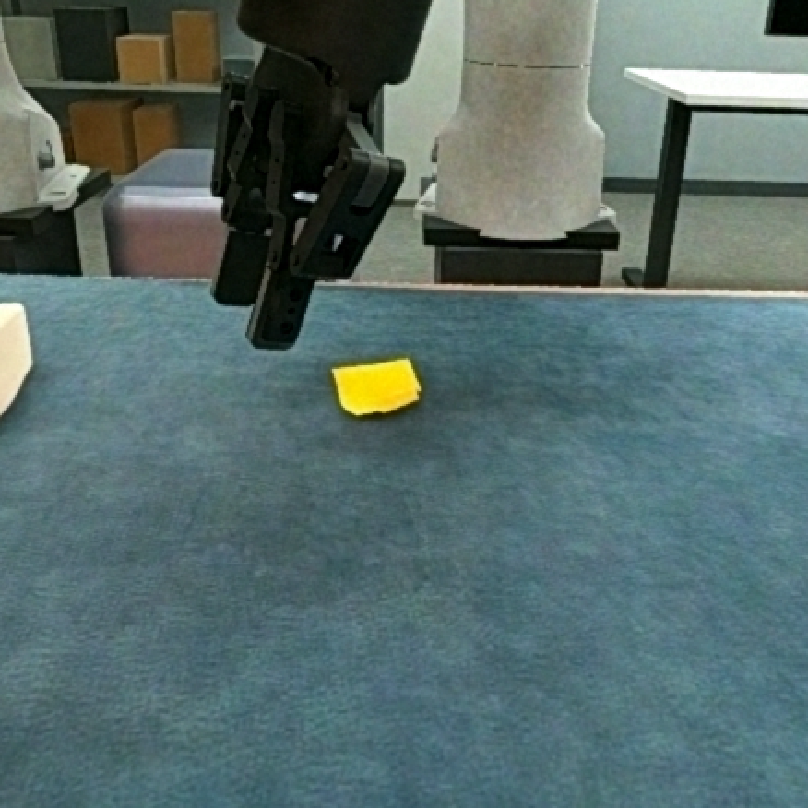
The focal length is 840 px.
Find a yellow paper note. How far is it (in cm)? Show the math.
Pixel: (388, 388)
Edges: (339, 393), (418, 382)
Span in the image = sqrt((418 - 339)^2 + (393 - 382)^2) = 80 px
Actual span: about 4.5 cm
Distance = focal length * actual span / span in the image = 840 * 4.5 / 80 = 47.2 cm
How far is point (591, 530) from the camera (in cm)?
35.1
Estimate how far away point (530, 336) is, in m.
0.542
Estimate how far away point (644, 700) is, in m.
0.268
